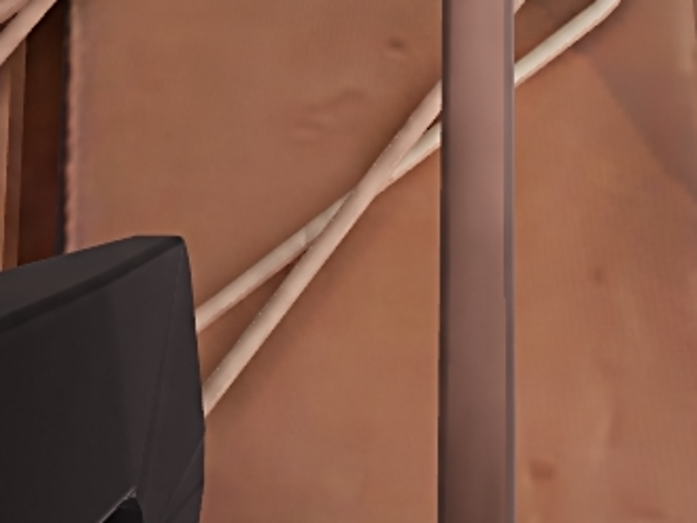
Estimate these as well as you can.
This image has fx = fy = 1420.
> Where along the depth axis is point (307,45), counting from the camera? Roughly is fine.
37cm
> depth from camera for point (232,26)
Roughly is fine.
37cm
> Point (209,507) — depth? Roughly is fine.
34cm
